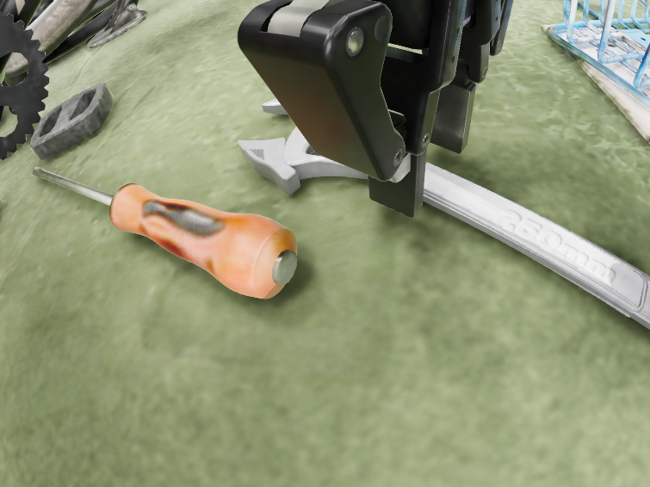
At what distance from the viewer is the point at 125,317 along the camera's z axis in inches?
6.79

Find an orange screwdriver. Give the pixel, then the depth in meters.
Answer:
(269, 264), 0.144 meters

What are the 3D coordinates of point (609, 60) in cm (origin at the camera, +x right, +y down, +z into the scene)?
(20.2, -14.2, 22.2)

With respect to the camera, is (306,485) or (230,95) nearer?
(306,485)

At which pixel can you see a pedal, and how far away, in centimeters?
[44,144], 26.1 centimeters

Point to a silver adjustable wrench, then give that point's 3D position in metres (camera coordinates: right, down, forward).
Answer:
(608, 287), at (0.114, 0.015, 0.133)

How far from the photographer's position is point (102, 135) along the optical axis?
27.3cm

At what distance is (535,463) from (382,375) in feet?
0.21

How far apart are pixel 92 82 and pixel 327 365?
1.253ft

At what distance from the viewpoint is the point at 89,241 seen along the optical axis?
20.7 cm

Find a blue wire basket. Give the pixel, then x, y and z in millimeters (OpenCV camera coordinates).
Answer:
(646, 46), at (263, -180, 235)

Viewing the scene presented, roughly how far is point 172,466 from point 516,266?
161mm

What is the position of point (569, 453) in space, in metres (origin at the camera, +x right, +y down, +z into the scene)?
(0.086, 0.072, 0.108)

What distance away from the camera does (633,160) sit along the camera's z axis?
0.18 m

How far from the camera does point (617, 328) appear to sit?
0.13 meters

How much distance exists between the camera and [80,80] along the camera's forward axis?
1.185ft

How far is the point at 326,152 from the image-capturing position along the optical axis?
0.12m

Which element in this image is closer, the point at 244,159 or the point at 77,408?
the point at 77,408

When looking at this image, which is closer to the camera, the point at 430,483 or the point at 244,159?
the point at 430,483

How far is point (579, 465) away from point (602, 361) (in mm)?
42

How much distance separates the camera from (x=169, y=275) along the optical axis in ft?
0.60
